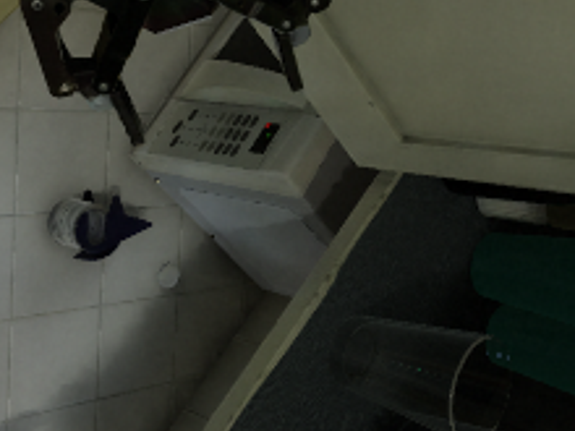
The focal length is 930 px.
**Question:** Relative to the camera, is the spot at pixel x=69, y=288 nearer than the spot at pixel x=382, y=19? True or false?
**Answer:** False

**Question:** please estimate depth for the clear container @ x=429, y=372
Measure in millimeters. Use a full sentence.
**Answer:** The camera sees the clear container @ x=429, y=372 at a depth of 704 mm.

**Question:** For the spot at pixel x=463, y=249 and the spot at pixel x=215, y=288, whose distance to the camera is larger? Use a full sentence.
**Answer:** Checking the spot at pixel x=463, y=249 against the spot at pixel x=215, y=288, the farther from the camera turns out to be the spot at pixel x=215, y=288.

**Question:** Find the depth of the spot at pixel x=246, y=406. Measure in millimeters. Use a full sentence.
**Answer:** In this image, the depth of the spot at pixel x=246, y=406 is roughly 731 mm.

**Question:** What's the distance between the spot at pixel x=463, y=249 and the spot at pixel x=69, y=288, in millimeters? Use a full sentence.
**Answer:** The segment joining the spot at pixel x=463, y=249 and the spot at pixel x=69, y=288 has a length of 430 mm.

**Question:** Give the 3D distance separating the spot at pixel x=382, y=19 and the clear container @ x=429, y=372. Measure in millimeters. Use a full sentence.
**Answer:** As the crow flies, the spot at pixel x=382, y=19 to the clear container @ x=429, y=372 is 267 mm.

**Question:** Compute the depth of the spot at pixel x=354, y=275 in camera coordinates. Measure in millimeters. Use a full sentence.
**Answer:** The estimated depth of the spot at pixel x=354, y=275 from the camera is 803 mm.

